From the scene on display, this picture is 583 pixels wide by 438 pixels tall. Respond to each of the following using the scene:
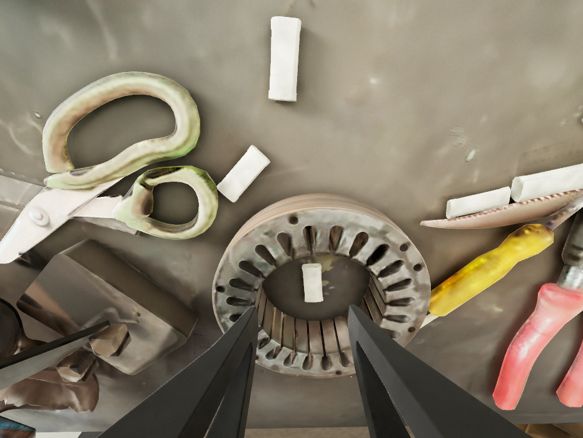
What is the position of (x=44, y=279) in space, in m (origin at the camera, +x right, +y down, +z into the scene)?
(-0.157, 0.039, 0.136)

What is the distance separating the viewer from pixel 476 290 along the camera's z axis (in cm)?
13.8

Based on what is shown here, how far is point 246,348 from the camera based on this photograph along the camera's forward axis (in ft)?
0.270

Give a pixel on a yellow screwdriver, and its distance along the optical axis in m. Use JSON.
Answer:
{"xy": [452, 289], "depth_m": 0.143}

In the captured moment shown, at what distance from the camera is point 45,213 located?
0.134 m

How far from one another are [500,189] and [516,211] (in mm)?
15

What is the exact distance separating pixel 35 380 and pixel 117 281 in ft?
0.459

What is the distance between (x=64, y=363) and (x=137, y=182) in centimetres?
12.9

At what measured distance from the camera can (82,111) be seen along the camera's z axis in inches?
4.42

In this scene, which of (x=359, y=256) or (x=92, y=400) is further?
(x=92, y=400)

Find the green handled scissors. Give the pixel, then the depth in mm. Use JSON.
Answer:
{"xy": [73, 189], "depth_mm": 128}

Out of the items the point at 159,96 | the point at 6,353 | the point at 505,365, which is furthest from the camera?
the point at 505,365

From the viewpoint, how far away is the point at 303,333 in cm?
16.0

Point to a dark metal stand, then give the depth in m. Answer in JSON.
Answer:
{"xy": [109, 297], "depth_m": 0.141}

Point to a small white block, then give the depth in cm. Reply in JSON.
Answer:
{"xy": [284, 84], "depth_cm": 10.8}

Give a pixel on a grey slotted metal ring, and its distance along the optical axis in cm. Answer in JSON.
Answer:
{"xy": [234, 291], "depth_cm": 12.7}

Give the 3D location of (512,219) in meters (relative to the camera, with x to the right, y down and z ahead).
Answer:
(0.127, 0.001, 0.129)

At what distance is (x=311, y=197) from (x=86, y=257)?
0.146 m

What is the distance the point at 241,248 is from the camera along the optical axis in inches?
4.58

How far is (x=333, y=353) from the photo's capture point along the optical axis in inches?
5.72

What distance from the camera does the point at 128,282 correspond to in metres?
0.146
